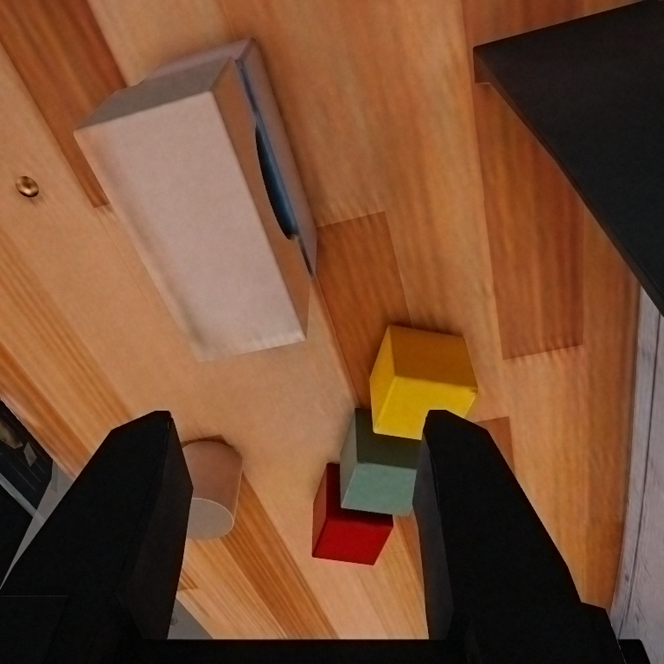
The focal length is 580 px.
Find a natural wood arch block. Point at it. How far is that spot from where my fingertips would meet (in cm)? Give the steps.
Where the fingertips would meet: pixel (301, 452), depth ≈ 11.4 cm
Natural wood arch block: pixel (197, 215), depth ≈ 12.1 cm
Forward = object depth − fingertip depth = 12.1 − 11.4 = 0.7 cm
Right of the fingertips ≈ -2.2 cm
Down from the fingertips ≈ -4.8 cm
Straight-line distance = √(forward² + right² + down²) = √(0.7² + (-2.2)² + (-4.8)²) = 5.3 cm
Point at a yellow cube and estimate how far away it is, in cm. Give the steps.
Pixel: (413, 382)
Edge pixels: (414, 439), (433, 332)
Size in the image = √((433 − 414)² + (439 − 332)²) = 109 px
True size ≈ 3.9 cm
Depth = focal length × true size ÷ size in the image = 580 × 3.9 ÷ 109 = 20.8 cm
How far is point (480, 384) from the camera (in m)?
0.230
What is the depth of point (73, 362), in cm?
22.3
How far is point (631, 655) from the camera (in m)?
0.079
